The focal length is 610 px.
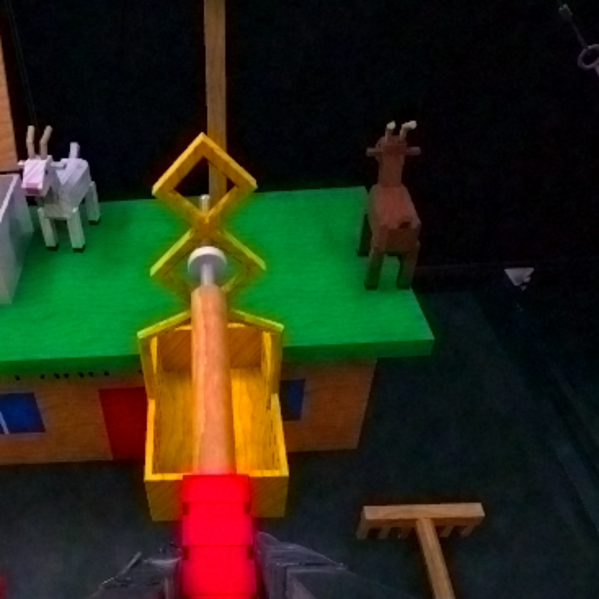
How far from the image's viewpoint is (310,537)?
41.4 centimetres

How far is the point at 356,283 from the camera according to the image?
399 millimetres

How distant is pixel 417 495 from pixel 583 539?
0.359 feet

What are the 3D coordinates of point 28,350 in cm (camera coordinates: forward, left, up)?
(32.8, 15.4, -2.8)

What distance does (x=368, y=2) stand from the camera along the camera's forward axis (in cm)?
52.9

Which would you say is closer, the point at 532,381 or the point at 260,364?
the point at 260,364

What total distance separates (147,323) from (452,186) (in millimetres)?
372

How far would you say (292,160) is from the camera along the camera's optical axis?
587mm

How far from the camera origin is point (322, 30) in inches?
20.96

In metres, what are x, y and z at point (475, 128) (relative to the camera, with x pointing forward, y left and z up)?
(0.602, -0.142, 0.137)

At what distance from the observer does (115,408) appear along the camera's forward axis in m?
0.42

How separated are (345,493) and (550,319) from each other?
301 millimetres

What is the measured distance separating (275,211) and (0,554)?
0.32 meters

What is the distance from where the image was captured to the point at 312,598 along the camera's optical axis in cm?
9.4

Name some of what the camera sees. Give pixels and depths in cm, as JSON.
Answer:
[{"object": "rake", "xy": [402, 519], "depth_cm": 39.8}, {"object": "white goat", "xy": [49, 180], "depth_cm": 37.0}, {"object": "brown goat", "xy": [400, 222], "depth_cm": 36.2}]

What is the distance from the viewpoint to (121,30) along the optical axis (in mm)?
501
